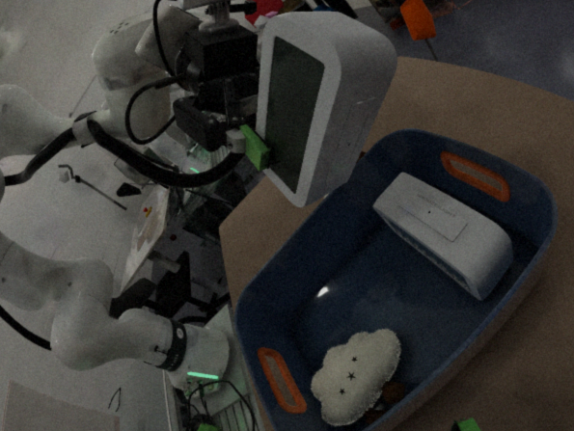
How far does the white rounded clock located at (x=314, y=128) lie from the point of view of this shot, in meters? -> About 0.154 m from the camera.
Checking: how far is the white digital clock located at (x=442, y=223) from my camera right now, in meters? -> Its depth is about 0.195 m.
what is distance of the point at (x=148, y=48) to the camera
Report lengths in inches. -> The camera is 9.2 in from the point at (x=148, y=48).
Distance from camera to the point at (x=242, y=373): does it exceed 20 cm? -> yes
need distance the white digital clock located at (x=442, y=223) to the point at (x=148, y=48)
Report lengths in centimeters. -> approx 32.5 cm
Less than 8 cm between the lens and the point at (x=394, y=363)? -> no
